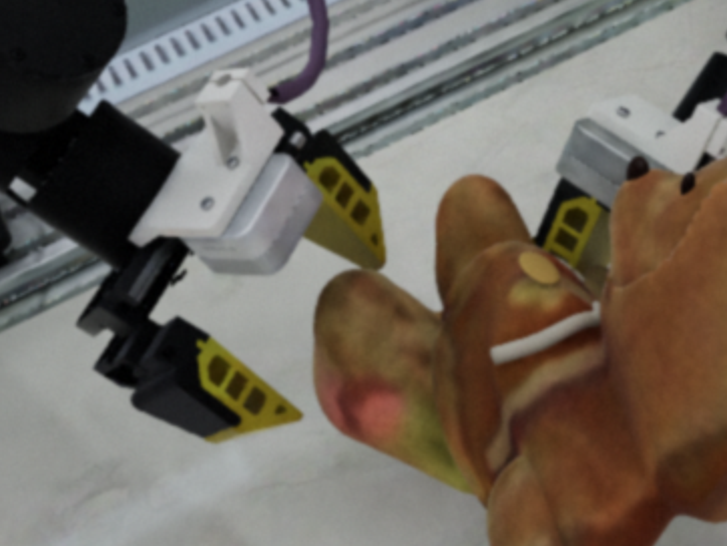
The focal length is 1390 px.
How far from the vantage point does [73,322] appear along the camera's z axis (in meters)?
0.81

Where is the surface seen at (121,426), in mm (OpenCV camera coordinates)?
(-133, 85, 773)

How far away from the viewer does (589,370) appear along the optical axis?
1.682ft

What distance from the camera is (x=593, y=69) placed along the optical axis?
0.85m

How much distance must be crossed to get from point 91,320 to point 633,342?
0.788 ft

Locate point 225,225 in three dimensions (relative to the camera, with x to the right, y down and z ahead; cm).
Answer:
(-5.0, -1.7, 51.5)

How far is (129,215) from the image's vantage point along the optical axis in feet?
1.87

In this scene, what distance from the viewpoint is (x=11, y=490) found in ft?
2.50

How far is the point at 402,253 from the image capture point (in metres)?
0.80

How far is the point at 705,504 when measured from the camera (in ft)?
1.55

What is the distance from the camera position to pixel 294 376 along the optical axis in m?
0.77

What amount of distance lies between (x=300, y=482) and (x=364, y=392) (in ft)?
0.50

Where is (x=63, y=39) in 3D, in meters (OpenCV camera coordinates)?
(-0.105, -0.082, 0.496)

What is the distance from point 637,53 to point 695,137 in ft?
1.09

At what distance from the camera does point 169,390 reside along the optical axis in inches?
22.22
